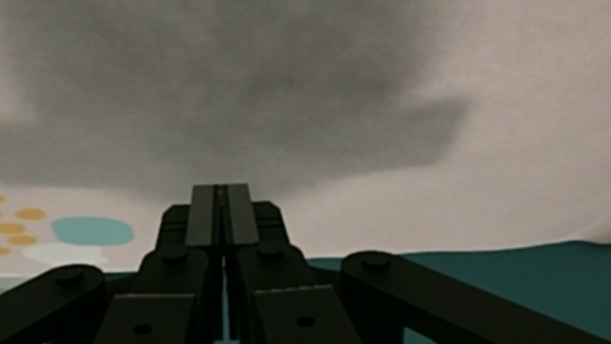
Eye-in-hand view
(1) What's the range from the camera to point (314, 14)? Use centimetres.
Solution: Roughly 13.7 centimeters from the viewpoint.
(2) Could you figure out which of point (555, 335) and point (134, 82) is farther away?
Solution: Point (134, 82), it's more distant.
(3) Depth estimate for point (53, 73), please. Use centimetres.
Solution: It's about 13.7 centimeters away.
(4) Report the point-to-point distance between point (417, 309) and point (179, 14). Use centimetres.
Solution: Around 7.5 centimeters.
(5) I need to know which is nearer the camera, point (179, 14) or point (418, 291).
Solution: Point (418, 291) is closest.
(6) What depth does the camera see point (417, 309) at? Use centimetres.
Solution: It's about 10.0 centimeters away.
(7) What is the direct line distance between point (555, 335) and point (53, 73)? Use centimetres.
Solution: Straight line: 11.1 centimeters.
